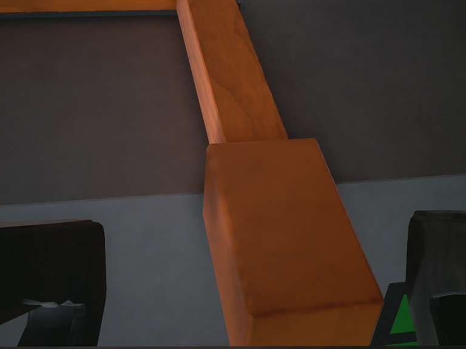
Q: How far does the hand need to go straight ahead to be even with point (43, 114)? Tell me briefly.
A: Looks like 4.6 centimetres.
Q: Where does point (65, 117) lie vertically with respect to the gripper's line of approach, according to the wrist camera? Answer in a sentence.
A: You need 1.1 centimetres up.
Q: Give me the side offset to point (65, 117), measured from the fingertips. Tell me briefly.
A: 4.0 centimetres to the left, approximately.
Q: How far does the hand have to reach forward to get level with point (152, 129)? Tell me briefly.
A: Roughly 4.4 centimetres.
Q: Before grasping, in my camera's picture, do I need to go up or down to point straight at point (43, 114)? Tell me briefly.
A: Up, toward point (43, 114).
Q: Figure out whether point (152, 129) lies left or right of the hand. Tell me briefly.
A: Left for point (152, 129).
